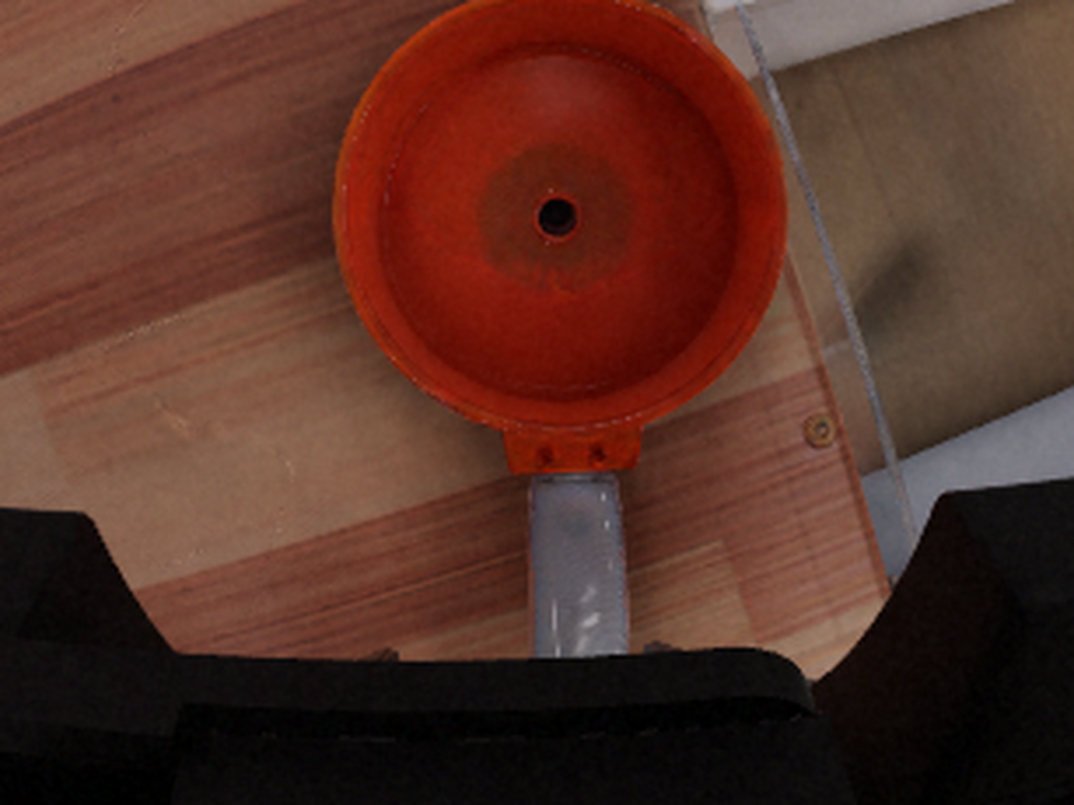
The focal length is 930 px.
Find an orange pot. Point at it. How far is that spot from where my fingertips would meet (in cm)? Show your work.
Where the fingertips would meet: at (521, 666), depth ≈ 15.3 cm
Orange pot: at (561, 190), depth ≈ 20.6 cm
Ahead = object depth - fingertip depth = 20.6 - 15.3 = 5.3 cm
Right of the fingertips ≈ 0.6 cm
Down from the fingertips ≈ -8.8 cm
Straight-line distance = sqrt(ahead^2 + right^2 + down^2) = sqrt(5.3^2 + 0.6^2 + (-8.8)^2) = 10.3 cm
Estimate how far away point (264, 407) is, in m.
0.204
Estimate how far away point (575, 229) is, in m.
0.205
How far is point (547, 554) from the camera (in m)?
0.179
